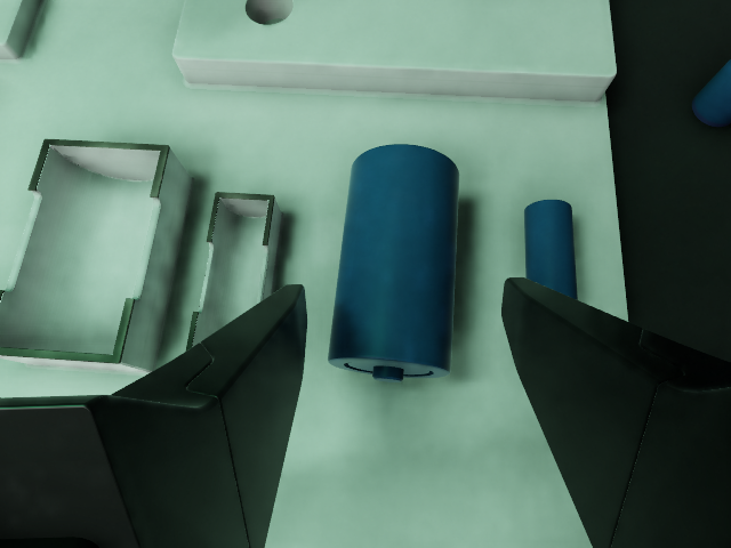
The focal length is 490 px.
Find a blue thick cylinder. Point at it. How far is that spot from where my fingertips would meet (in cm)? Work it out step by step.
Where the fingertips would meet: pixel (404, 302), depth ~ 11.3 cm
Blue thick cylinder: pixel (384, 198), depth ~ 12.7 cm
Forward = object depth - fingertip depth = 12.7 - 11.3 = 1.4 cm
Right of the fingertips ~ -0.4 cm
Down from the fingertips ~ -2.7 cm
Straight-line distance = sqrt(forward**2 + right**2 + down**2) = sqrt(1.4**2 + (-0.4)**2 + (-2.7)**2) = 3.1 cm
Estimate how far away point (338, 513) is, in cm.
13.2
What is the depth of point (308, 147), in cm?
16.9
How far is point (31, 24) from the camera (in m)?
0.186
